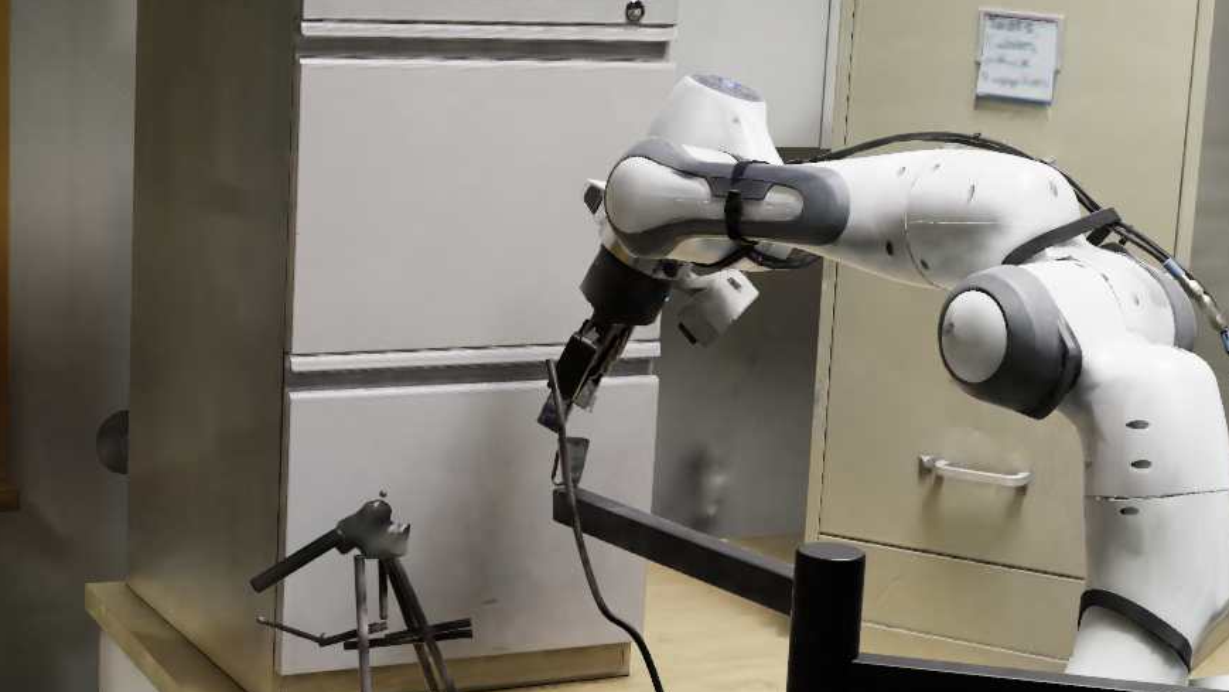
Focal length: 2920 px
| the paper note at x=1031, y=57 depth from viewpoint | 9.3 feet |
